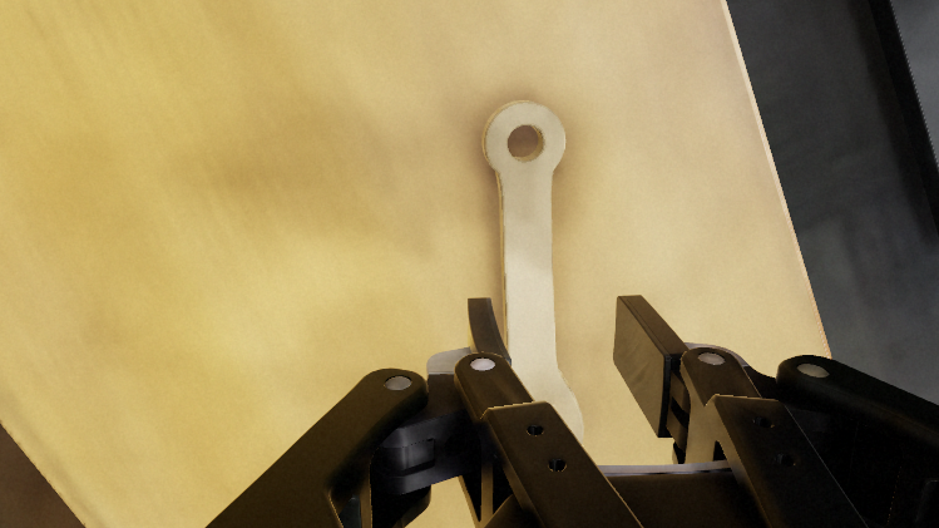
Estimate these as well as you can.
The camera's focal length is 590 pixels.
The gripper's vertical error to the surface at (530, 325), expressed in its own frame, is 1.9 centimetres down.
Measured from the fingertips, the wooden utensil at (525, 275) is 4.2 centimetres away.
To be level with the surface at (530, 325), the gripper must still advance 4.2 centimetres.
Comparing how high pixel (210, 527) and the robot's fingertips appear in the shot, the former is lower.
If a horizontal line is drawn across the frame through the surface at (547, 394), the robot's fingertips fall above it.
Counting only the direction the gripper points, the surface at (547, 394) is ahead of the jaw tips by 4.1 centimetres.
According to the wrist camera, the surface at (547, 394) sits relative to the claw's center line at 4.7 centimetres down.
